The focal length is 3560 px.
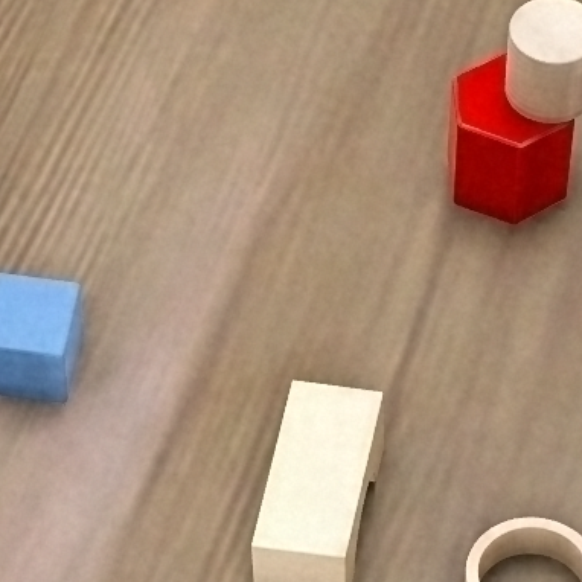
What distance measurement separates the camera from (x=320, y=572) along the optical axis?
105.5cm

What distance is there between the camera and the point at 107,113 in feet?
3.903

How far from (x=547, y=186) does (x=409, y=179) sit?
0.048m

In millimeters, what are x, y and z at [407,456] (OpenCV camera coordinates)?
(36, 51, 1102)

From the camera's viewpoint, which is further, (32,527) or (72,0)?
(72,0)

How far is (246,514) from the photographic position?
42.87 inches

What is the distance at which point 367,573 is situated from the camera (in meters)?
1.075

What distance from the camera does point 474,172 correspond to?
1.146m

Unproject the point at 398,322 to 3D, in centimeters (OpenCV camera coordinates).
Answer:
(3.4, 1.0, 113.4)

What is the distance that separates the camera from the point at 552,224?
115.9cm

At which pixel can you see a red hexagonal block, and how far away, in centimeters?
[506, 156], 113.3 centimeters

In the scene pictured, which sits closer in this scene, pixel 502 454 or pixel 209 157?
pixel 502 454

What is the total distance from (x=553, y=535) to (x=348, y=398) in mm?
75

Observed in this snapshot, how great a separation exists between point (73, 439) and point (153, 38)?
0.555 feet

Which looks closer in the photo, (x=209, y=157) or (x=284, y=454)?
(x=284, y=454)

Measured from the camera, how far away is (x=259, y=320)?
3.724ft

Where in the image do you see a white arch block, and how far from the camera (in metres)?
[302, 511], 1.057 metres

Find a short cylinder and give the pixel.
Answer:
[541,60]

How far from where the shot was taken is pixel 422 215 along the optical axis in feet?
3.810

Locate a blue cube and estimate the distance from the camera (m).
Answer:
(22, 343), 1.097 m

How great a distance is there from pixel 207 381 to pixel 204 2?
16.2 centimetres
